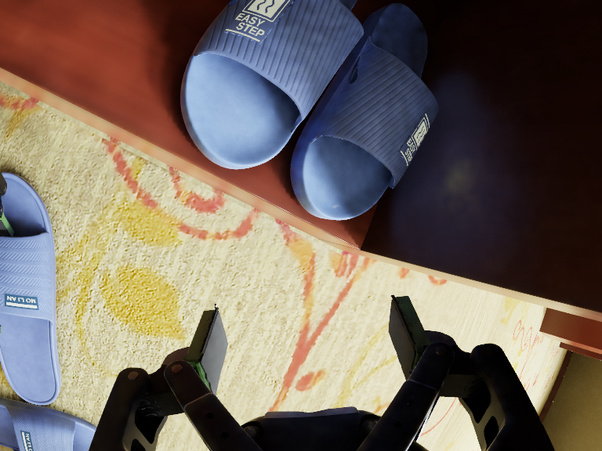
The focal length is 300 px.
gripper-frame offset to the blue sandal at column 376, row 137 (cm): 6 right, 8 up, 12 forward
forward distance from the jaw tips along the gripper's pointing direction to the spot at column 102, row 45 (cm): 8
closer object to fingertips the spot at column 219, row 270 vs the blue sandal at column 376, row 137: blue sandal at column 376, row 137
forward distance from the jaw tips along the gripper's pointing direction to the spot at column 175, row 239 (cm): 15
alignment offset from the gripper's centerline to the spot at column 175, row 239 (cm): 14 left, 3 down
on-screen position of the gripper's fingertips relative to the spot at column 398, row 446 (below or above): above
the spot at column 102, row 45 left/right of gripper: left
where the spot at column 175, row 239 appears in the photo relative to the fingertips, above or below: above
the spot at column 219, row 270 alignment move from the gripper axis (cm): 9 left, 7 down
